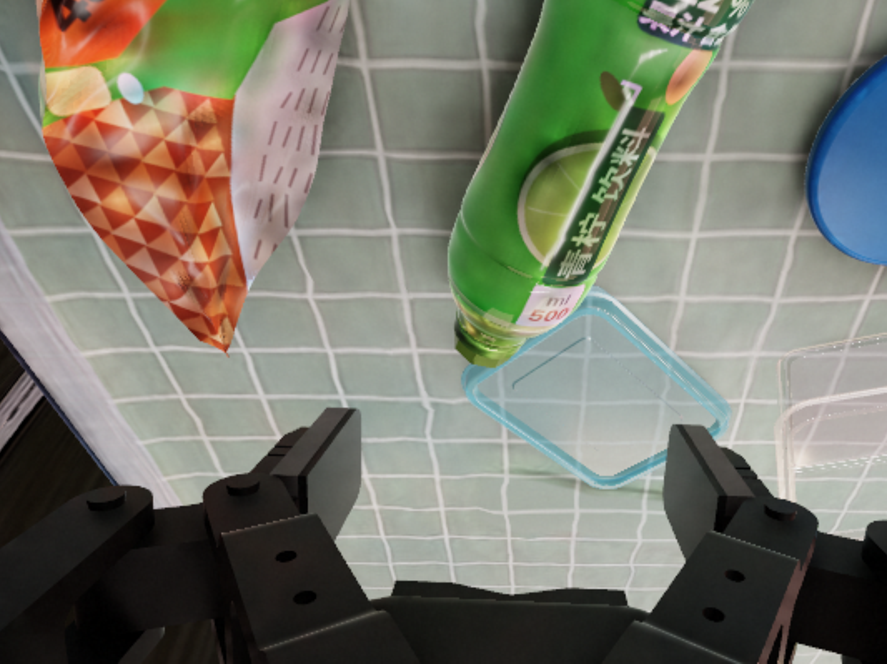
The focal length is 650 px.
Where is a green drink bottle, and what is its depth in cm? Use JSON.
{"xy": [568, 138], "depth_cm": 21.7}
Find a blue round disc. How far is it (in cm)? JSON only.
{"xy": [884, 120], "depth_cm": 25.9}
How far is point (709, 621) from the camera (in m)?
0.07
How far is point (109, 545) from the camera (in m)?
0.09
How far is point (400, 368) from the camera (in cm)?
37.4
